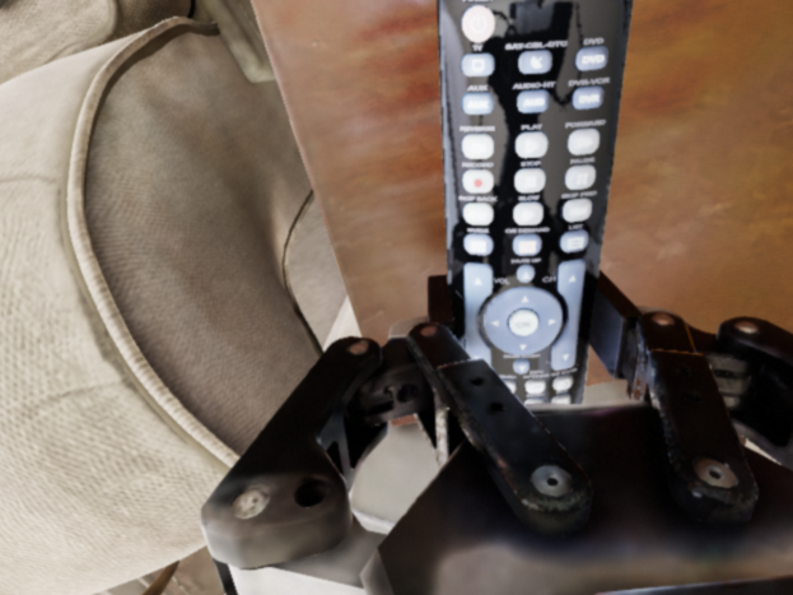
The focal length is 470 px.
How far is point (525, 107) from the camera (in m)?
0.121
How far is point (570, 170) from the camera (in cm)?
12.9
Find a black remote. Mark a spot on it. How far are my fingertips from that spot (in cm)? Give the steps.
Where the fingertips would meet: at (511, 293), depth ≈ 17.3 cm
Black remote: at (523, 102), depth ≈ 12.1 cm
Ahead = object depth - fingertip depth = 12.1 - 17.3 = -5.2 cm
Right of the fingertips ≈ -0.6 cm
Down from the fingertips ≈ -5.0 cm
Distance = √(ahead² + right² + down²) = √((-5.2)² + (-0.6)² + (-5.0)²) = 7.2 cm
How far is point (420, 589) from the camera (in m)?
0.065
